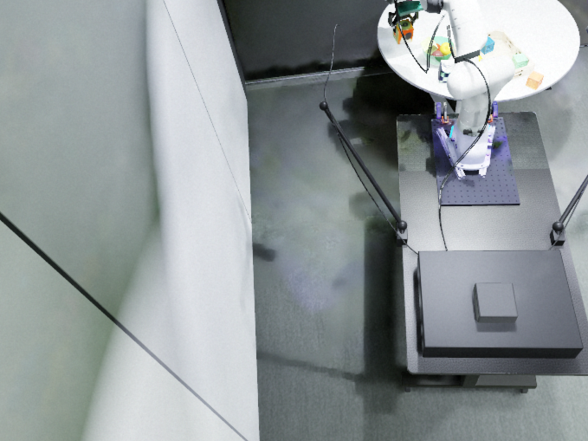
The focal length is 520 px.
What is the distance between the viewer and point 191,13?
7.469ft

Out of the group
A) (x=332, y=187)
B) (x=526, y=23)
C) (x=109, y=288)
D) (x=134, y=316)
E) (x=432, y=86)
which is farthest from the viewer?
(x=332, y=187)

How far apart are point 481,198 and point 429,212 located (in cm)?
20.8

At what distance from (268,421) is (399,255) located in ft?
3.506

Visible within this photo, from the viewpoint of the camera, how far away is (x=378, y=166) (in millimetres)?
3131

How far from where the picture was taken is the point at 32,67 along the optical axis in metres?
0.955

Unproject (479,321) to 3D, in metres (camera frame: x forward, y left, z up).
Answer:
(1.598, -0.582, -0.318)

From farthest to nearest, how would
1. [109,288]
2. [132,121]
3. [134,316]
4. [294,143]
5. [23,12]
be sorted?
[294,143], [132,121], [134,316], [109,288], [23,12]

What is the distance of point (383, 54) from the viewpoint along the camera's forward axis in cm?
258.8

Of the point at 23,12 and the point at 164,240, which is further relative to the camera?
the point at 164,240

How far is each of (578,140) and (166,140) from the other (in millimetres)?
2528

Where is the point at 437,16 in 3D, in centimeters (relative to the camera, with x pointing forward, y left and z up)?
(269.7, -75.3, 106.6)

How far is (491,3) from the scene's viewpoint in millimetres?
2704

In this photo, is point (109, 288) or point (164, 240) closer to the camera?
point (109, 288)

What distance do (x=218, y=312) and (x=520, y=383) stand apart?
1.338 meters

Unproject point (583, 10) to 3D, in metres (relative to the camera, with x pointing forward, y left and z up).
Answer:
(3.227, -1.861, 1.351)

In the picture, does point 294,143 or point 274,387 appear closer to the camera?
point 274,387

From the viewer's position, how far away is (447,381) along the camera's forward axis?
2.264 meters

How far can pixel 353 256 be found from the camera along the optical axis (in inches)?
111.05

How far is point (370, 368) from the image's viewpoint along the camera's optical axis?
247.3 cm

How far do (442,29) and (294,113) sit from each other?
3.789ft

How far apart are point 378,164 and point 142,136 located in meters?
1.928

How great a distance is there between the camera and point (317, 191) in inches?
121.67
